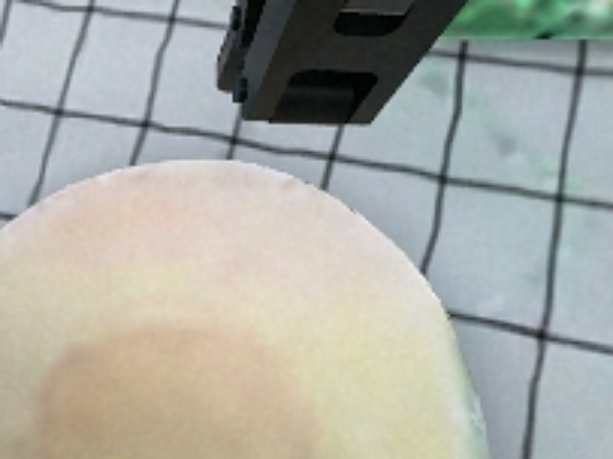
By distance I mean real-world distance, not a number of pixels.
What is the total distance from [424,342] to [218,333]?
0.069 m

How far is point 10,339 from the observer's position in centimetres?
26.1

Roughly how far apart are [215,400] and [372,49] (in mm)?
169

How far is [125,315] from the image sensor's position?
0.264m

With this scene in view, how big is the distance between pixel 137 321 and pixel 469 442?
0.378 feet

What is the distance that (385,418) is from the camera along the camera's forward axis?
0.815 feet

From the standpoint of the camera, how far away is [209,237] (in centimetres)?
26.1

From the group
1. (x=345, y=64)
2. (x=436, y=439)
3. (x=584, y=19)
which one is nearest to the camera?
(x=345, y=64)

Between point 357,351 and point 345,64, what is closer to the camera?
point 345,64

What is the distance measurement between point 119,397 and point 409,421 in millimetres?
98

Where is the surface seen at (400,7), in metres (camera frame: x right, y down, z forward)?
(0.013, -0.032, 0.108)

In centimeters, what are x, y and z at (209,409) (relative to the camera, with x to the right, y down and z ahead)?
(-3.4, 6.3, 25.6)

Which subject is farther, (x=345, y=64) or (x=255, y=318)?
(x=255, y=318)

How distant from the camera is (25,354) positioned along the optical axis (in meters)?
0.260

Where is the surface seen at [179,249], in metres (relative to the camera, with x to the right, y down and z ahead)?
(-0.046, 0.007, 0.263)

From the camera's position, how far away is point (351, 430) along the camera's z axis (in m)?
0.251

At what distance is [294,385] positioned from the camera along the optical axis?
258mm

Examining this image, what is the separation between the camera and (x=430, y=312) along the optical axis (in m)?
0.243

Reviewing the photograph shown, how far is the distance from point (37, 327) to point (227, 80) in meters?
0.135

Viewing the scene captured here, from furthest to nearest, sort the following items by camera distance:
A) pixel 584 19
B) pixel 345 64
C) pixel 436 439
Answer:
pixel 584 19 > pixel 436 439 > pixel 345 64

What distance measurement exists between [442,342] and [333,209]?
5.3 cm

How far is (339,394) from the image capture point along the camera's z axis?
10.00 inches
